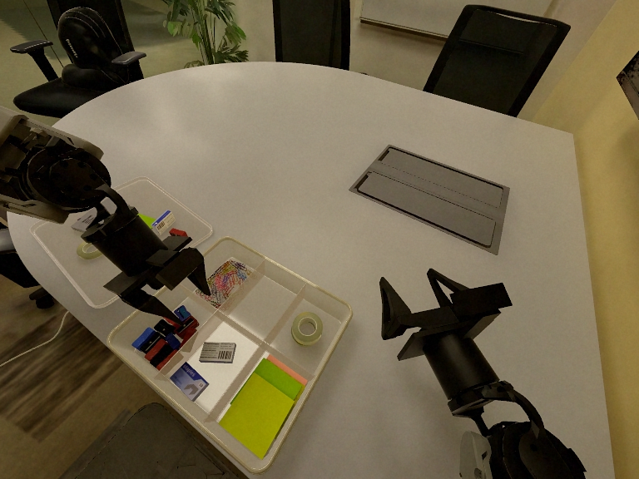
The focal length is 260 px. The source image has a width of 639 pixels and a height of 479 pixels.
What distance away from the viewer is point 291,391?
38.5 centimetres

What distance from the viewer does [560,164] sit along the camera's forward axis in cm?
90.5

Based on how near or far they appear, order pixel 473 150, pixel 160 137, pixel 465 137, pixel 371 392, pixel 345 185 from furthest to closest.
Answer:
1. pixel 465 137
2. pixel 473 150
3. pixel 160 137
4. pixel 345 185
5. pixel 371 392

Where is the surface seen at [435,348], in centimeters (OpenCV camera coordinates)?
(13.0, 12.2, 28.7)

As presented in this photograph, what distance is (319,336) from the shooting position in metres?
0.421

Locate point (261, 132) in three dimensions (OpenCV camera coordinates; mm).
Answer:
(-201, -372, 892)

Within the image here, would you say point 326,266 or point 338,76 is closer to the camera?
point 326,266

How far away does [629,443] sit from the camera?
36.3cm

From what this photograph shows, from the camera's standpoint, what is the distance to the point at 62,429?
2.915ft

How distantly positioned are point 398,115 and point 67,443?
169.8 centimetres

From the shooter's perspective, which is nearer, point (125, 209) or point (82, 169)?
point (82, 169)

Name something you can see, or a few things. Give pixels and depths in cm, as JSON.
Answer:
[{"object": "chair", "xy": [474, 55], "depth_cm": 119.4}, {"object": "clear organizer tray", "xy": [245, 314], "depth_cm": 46.7}, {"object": "grey table cable hatch", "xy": [406, 177], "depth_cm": 78.1}]

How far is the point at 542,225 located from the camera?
688mm

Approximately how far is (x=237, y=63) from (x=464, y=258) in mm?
1413

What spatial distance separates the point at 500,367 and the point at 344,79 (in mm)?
1339

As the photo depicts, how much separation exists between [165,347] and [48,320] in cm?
119.3

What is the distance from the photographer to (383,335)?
1.096 feet

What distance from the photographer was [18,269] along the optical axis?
745 mm
